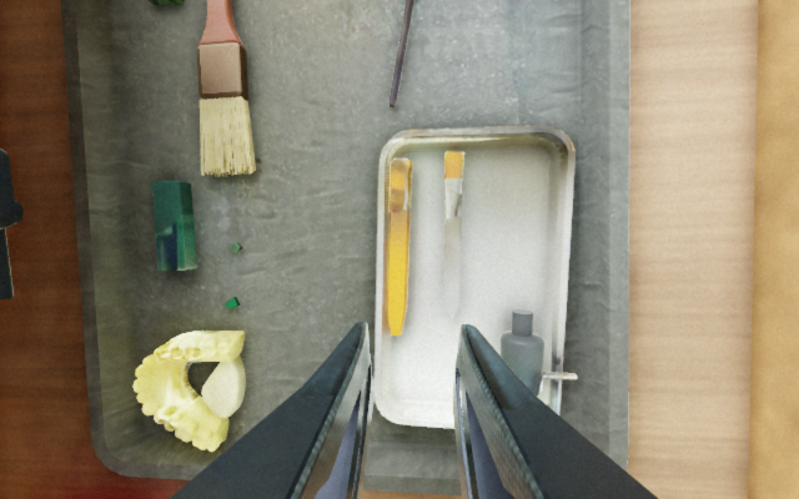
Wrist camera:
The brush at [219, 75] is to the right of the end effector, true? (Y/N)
N

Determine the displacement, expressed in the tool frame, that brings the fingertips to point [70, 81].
left: 18.5 cm; up: 6.1 cm; forward: 12.4 cm

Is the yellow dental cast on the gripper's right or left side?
left

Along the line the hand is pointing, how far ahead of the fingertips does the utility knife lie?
7.7 cm

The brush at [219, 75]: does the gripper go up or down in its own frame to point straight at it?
up

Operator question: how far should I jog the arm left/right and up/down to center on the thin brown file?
left: 1.0 cm; up: 5.4 cm

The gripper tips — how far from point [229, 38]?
18.5 cm

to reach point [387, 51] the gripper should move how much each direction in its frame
left: 1.4 cm; up: 7.5 cm; forward: 13.4 cm

